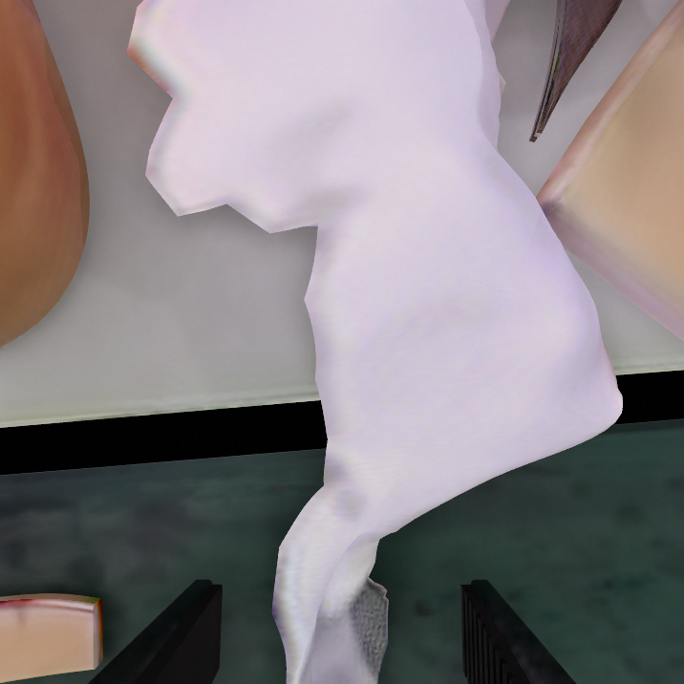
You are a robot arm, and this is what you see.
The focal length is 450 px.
As far as I can tell, the white cloth seen at (398,16) is 3.0 inches from the camera.
The scene depth at pixel (348,389) is 3.7 inches.
In camera coordinates, pixel (296,99) has a depth of 3.3 inches.
Pixel (453,407) has a depth from the camera of 3.4 inches.
The image puts pixel (166,676) at a depth of 3.3 inches.
The depth of pixel (540,670) is 3.1 inches.
Measured from the camera, pixel (58,289) is 3.8 inches away.
Straight-line distance, pixel (540,670) to the white cloth seen at (398,16): 4.5 inches.
